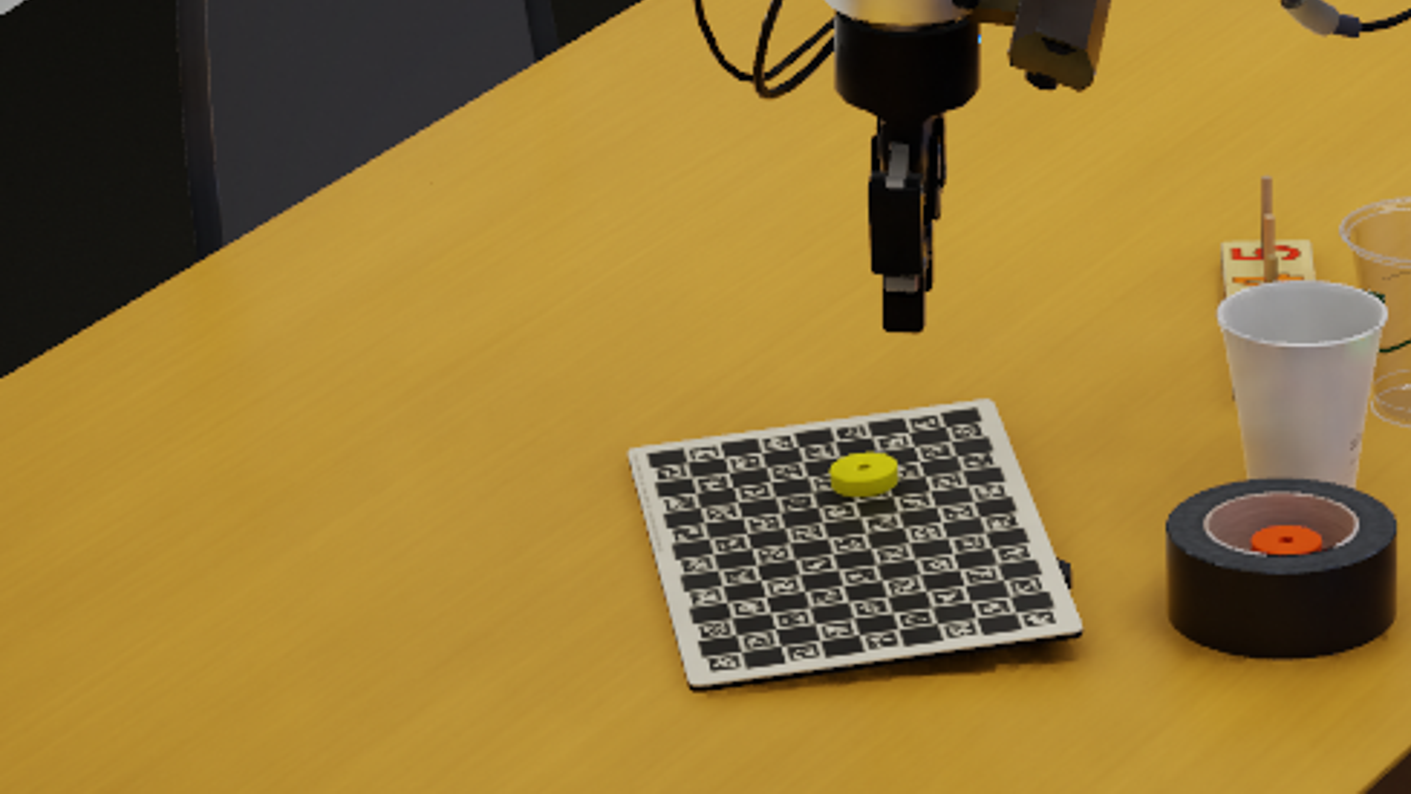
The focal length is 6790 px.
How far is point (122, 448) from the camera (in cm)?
368.2
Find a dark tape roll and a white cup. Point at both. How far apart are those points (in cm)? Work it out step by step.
Dark tape roll: at (1297, 607), depth ≈ 339.0 cm
White cup: at (1288, 368), depth ≈ 351.4 cm
Difference across the image ≈ 11.7 cm
Depth difference = 351.4 - 339.0 = 12.4 cm
Straight-line distance = √(difference across the image² + depth difference²) = √(11.7² + 12.4²) = 17.0 cm
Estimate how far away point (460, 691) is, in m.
3.39
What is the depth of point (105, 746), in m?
3.34
